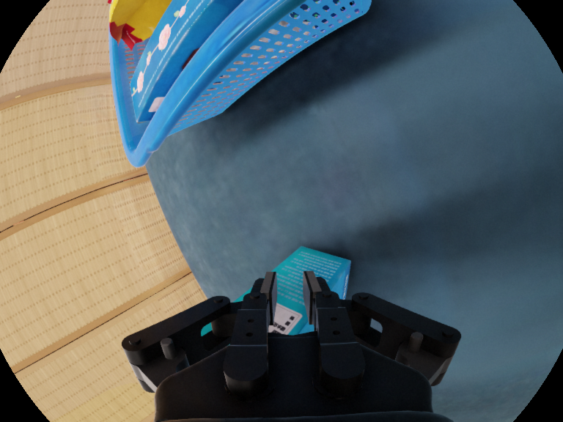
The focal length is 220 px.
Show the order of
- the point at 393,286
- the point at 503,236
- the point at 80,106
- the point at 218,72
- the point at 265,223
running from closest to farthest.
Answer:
1. the point at 218,72
2. the point at 503,236
3. the point at 393,286
4. the point at 265,223
5. the point at 80,106

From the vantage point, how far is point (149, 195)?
85.2cm

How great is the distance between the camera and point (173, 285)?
2.855ft

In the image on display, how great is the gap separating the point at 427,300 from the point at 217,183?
26.7 centimetres

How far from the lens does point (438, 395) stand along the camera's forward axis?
167 millimetres

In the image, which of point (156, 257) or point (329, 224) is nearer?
point (329, 224)

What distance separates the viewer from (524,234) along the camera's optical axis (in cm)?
8.8

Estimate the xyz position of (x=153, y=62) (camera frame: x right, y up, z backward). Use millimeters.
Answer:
(-96, 111, -115)

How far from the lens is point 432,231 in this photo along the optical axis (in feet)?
0.45

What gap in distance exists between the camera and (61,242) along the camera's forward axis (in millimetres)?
511

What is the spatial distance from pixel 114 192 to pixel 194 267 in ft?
2.13

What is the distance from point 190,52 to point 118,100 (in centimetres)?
11.5

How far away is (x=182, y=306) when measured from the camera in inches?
34.23

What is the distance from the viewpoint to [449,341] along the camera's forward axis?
51 mm

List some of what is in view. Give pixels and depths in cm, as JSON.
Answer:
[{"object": "blue basket", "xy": [192, 83], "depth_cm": 8.3}]

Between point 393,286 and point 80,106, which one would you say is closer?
point 393,286

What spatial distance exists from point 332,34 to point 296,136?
0.10 meters

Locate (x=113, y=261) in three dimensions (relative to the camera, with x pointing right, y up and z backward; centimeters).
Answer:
(-68.8, -20.8, -67.9)
